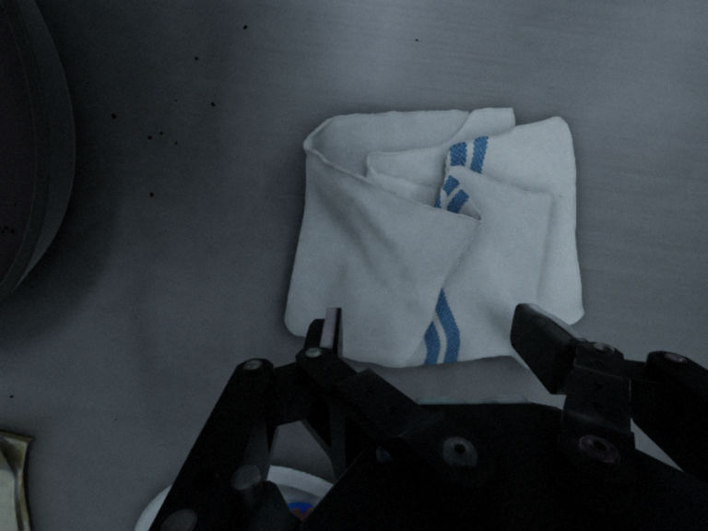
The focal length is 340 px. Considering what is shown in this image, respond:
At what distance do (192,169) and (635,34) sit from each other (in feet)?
0.955

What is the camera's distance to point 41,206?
0.175m

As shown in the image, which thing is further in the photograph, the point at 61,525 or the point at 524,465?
the point at 61,525

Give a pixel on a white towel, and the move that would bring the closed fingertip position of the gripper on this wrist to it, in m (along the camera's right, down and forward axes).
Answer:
(451, 213), offset (0.021, -0.054, 0.023)

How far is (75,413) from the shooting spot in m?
0.280

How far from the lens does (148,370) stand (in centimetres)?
26.9

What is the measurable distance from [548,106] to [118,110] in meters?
0.276

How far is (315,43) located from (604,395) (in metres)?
0.225

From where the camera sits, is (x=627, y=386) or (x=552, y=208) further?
(x=552, y=208)

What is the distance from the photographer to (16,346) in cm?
26.3

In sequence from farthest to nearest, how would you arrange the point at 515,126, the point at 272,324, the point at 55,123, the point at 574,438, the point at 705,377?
1. the point at 272,324
2. the point at 515,126
3. the point at 55,123
4. the point at 705,377
5. the point at 574,438

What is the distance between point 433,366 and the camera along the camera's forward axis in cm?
26.8

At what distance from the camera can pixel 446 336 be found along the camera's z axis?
9.22 inches

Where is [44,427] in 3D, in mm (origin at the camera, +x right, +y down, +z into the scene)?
(-260, 136, 284)

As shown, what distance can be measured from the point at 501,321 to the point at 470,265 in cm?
4.5

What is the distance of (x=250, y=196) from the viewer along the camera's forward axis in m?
0.232

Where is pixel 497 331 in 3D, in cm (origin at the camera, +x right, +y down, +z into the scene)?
(10.1, 4.7, 23.8)

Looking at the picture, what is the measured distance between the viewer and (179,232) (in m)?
0.239
